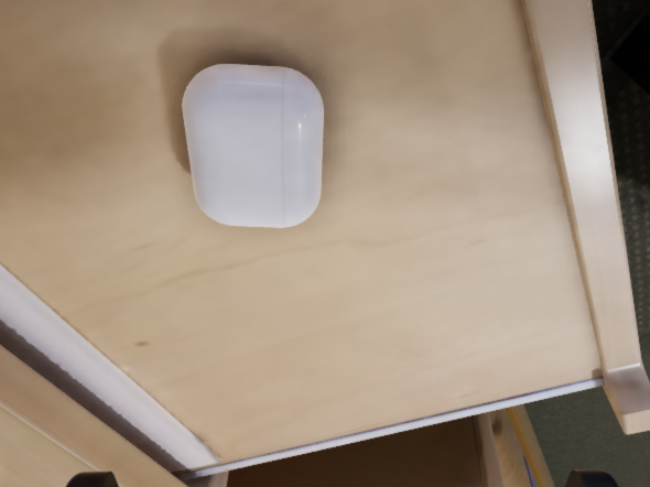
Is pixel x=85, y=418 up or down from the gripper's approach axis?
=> down
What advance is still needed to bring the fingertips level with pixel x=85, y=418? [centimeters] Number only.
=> 9.3
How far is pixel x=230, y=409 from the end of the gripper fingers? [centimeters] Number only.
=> 19.9
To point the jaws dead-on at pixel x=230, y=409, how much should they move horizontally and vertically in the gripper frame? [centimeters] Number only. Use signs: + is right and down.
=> (-6.3, 15.1)
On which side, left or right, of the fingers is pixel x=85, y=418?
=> left
